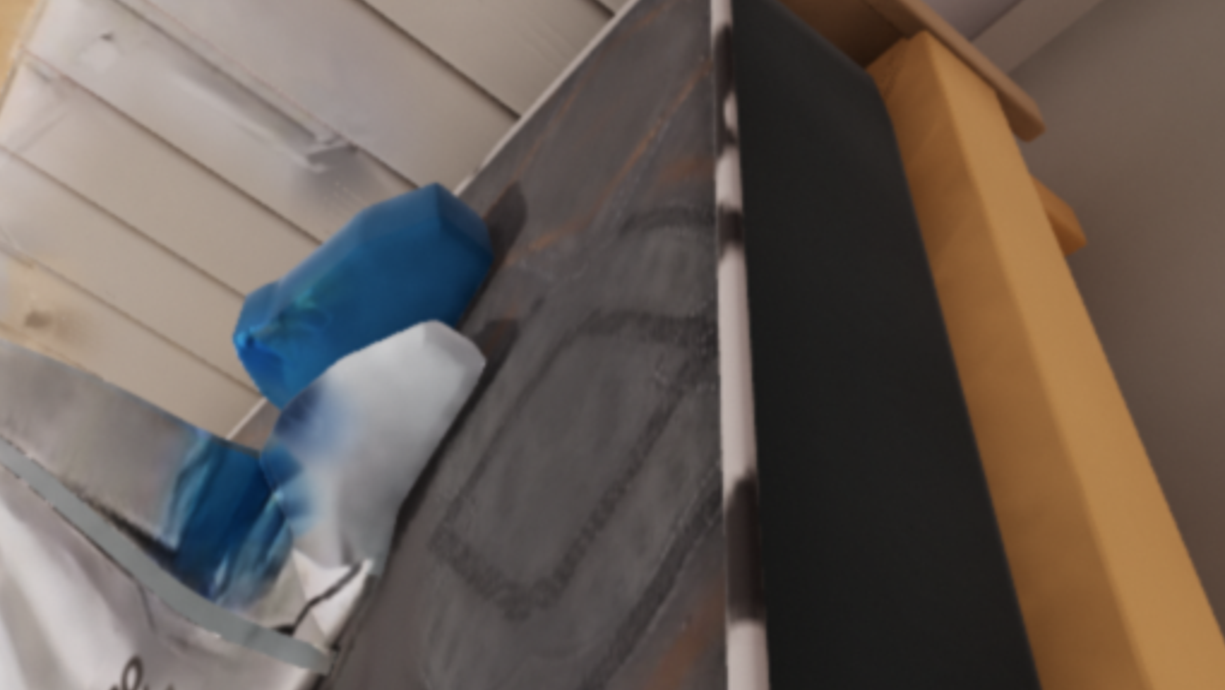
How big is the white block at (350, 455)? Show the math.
Real size ~ 19.1 cm
Endpoints: (295, 569), (412, 327)
Size in the image = sqrt((412 - 295)**2 + (569 - 327)**2) = 269 px
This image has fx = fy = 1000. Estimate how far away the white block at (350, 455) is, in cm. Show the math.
Distance from the camera = focal length * real size / size in the image = 1000 * 19.1 / 269 = 71.0 cm
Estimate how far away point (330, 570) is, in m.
0.705
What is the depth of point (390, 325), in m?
0.842
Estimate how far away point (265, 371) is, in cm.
84.8
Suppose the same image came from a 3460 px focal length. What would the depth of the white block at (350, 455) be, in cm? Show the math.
Distance from the camera = focal length * real size / size in the image = 3460 * 19.1 / 269 = 245.7 cm
